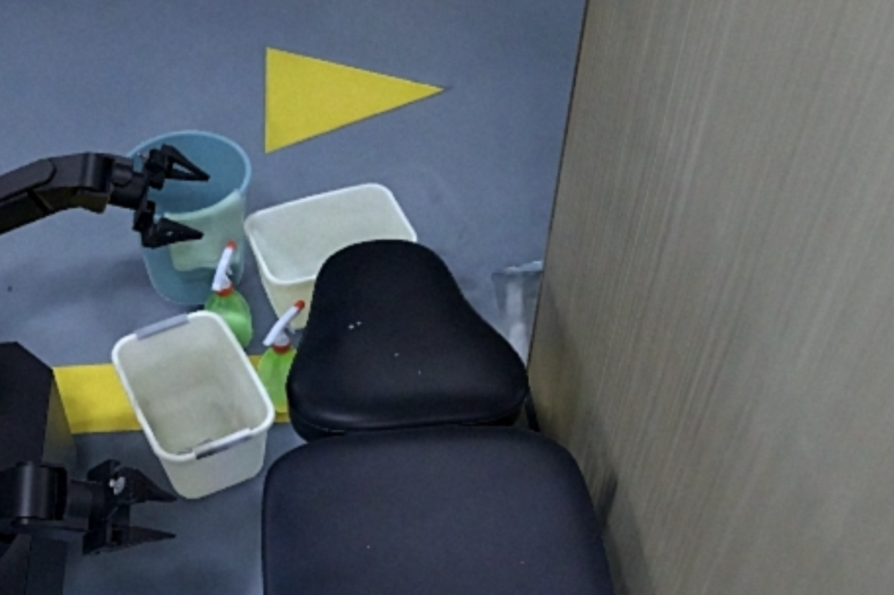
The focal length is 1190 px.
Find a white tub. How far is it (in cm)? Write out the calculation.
Pixel: (167, 395)
Edge pixels: (160, 322), (239, 480)
Apparent span = √((239 - 160)² + (480 - 322)²) = 177 px
True span ≈ 29.4 cm
Depth = focal length · true span / apparent span = 1190 · 29.4 / 177 = 197.7 cm
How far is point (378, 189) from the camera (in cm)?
216.9
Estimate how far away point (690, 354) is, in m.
1.130
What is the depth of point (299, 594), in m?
1.277
